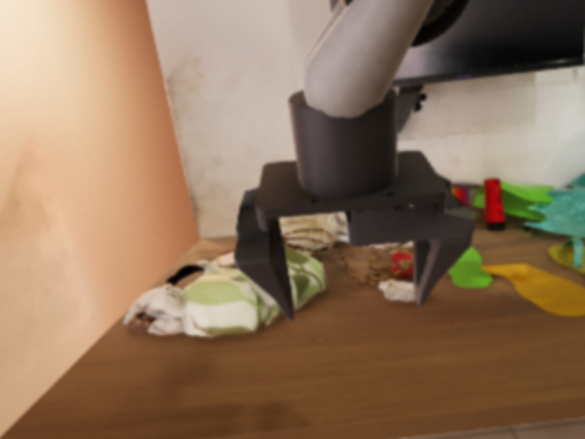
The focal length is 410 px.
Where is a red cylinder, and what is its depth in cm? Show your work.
Position in the image: (497, 212)
Edges: (494, 178), (494, 230)
Span in pixels = 230 − 178 = 52 px
True span ≈ 11.9 cm
Distance = focal length × true span ÷ span in pixels = 410 × 11.9 ÷ 52 = 93.8 cm
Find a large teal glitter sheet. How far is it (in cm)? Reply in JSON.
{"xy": [573, 221], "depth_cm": 88.0}
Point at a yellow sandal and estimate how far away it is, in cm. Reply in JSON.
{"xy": [582, 264], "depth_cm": 72.2}
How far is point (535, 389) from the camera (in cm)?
42.3
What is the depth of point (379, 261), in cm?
82.4
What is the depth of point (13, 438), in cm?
40.6
